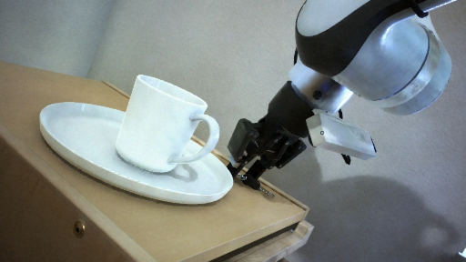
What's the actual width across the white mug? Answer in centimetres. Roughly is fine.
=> 11 cm or so.
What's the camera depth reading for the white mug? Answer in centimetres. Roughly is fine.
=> Roughly 45 cm from the viewpoint.
